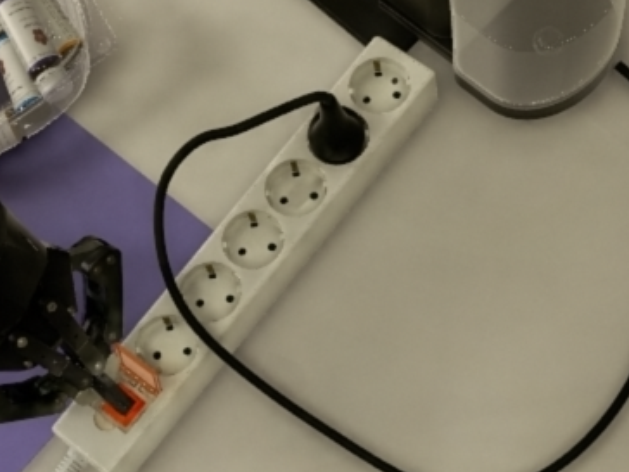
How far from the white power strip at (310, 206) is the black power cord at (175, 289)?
approx. 11.1 centimetres
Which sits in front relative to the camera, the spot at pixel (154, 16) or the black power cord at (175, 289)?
the black power cord at (175, 289)
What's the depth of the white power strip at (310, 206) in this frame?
approx. 99.7 centimetres
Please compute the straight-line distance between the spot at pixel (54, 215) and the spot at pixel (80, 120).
approx. 7.0 centimetres
